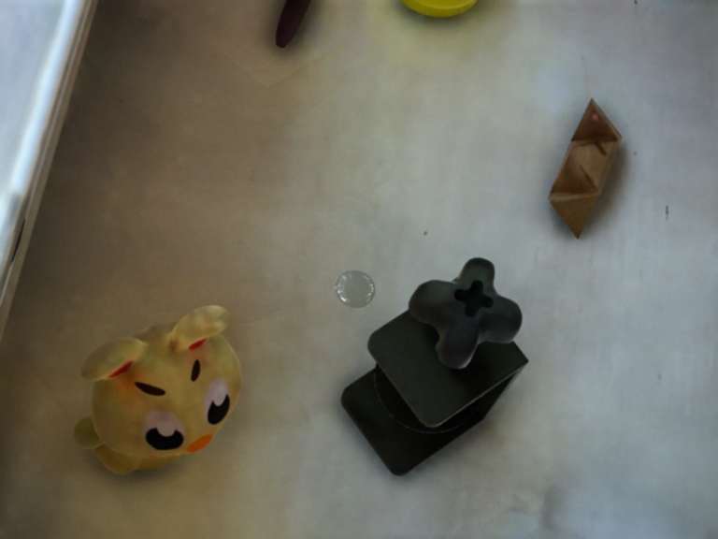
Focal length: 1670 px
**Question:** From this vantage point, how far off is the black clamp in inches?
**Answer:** The distance between the camera and the black clamp comes out to 24.8 inches.

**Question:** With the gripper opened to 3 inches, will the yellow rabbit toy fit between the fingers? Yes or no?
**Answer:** Yes.

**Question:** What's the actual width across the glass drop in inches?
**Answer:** Width-wise, the glass drop comes in at 0.7 inches.

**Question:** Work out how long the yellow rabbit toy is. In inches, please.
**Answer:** The estimate for the length of the yellow rabbit toy is 2.9 inches.

